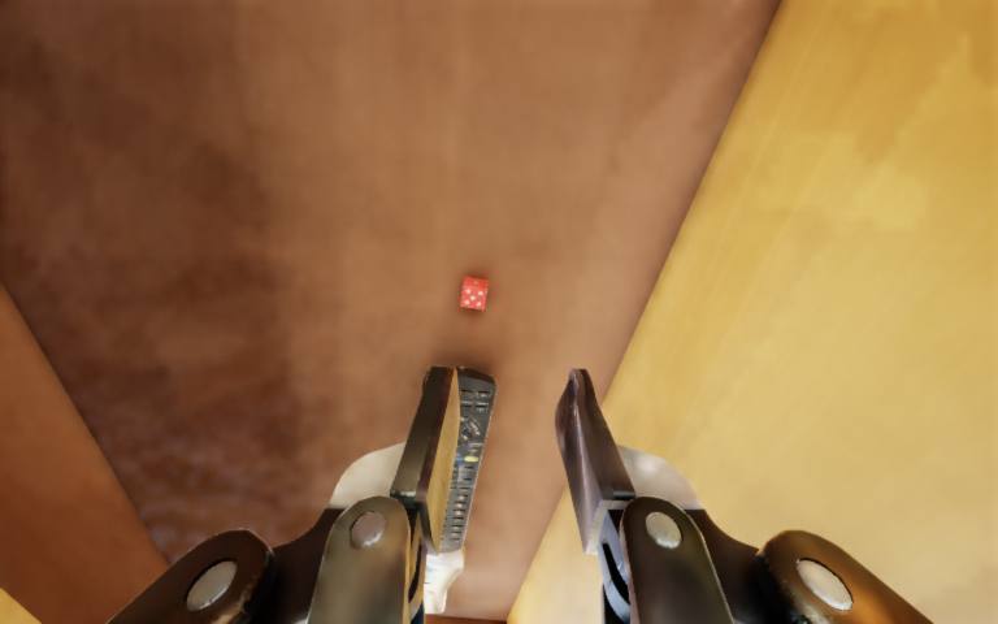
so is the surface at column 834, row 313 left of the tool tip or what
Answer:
No
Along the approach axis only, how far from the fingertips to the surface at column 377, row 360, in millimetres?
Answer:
The surface at column 377, row 360 is 109 millimetres ahead.
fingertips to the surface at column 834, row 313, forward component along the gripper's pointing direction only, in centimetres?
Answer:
1.4 centimetres along the approach axis.
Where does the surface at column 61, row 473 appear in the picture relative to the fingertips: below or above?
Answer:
In the picture, the surface at column 61, row 473 is below the fingertips.
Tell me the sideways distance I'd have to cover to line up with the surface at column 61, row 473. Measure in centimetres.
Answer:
Around 34.5 centimetres to the left.
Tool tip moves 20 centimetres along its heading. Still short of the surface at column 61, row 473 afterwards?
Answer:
No
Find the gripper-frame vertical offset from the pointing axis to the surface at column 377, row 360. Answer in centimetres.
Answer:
It's 7.3 centimetres down.
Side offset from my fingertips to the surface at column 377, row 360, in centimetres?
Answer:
Looks like 9.0 centimetres to the left.
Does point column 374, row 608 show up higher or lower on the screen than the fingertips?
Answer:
Point column 374, row 608 is lower in the image.
